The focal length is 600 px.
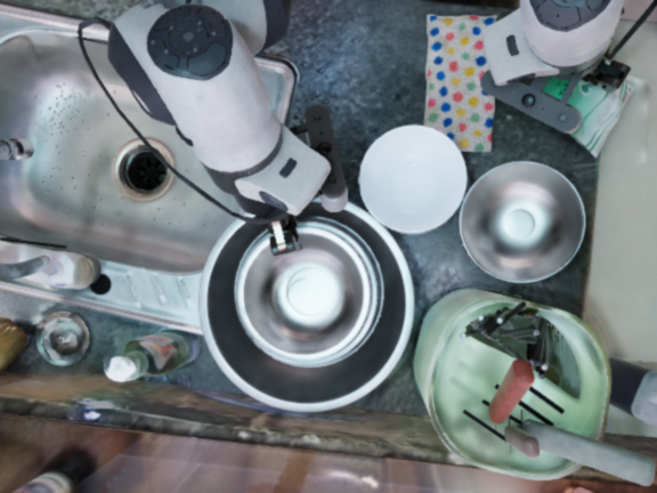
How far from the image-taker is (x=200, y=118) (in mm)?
505

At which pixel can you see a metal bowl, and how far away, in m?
(358, 339), 0.776 m

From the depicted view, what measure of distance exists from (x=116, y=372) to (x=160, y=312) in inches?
8.13

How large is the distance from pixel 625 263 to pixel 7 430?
83.9 centimetres

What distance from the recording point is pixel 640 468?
553mm

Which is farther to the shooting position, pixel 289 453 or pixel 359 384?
pixel 359 384

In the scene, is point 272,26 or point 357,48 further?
point 357,48

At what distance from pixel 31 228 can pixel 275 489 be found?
63.4 centimetres

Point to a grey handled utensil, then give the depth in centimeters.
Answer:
[578, 445], 59.0 centimeters

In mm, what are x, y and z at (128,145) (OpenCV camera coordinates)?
(-354, -179, 1078)

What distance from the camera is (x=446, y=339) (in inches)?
24.99

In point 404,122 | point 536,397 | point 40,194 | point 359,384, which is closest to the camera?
point 536,397

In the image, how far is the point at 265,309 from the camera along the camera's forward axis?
2.748 feet

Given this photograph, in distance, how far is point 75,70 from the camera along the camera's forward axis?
1.056m

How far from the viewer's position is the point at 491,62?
0.644 meters

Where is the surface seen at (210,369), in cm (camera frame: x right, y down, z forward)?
(-17.3, 18.0, 88.8)

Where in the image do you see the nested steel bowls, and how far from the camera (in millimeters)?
[290, 295], 848 millimeters

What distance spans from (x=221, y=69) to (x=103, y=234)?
667 millimetres

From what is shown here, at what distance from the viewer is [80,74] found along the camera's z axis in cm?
106.2

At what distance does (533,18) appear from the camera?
497 mm
